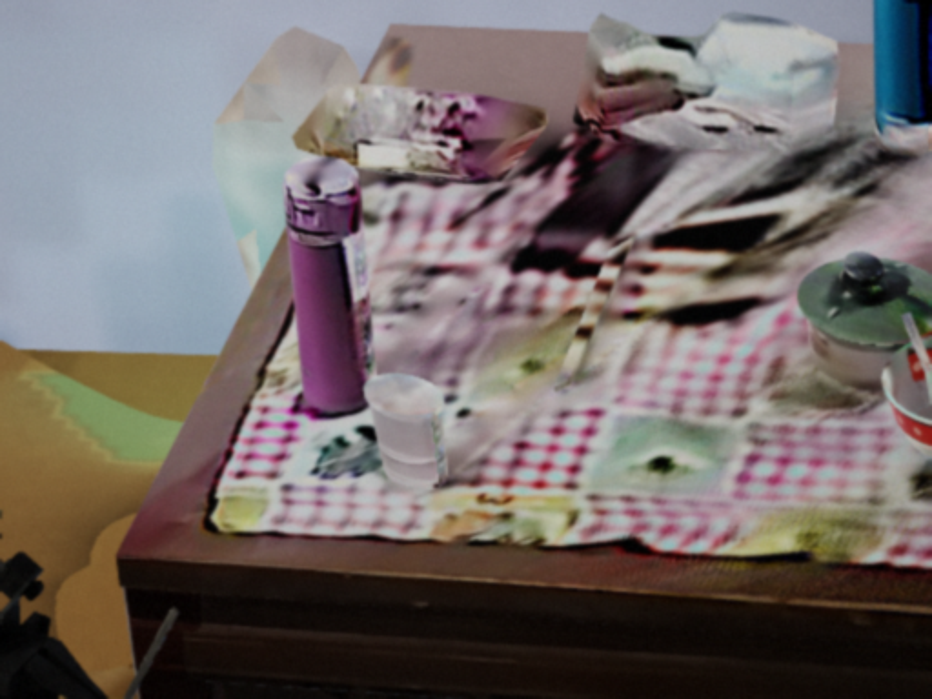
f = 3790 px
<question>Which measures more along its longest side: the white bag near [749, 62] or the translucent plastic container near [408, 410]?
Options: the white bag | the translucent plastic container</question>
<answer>the white bag</answer>
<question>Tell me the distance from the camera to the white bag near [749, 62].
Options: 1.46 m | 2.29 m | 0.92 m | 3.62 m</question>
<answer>3.62 m</answer>
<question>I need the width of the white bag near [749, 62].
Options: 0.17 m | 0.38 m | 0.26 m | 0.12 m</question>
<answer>0.12 m</answer>
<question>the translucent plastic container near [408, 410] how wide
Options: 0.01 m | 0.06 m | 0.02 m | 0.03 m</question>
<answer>0.06 m</answer>
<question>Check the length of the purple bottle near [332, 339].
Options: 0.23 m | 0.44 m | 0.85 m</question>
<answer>0.23 m</answer>
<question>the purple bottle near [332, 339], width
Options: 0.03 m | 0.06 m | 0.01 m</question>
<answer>0.06 m</answer>
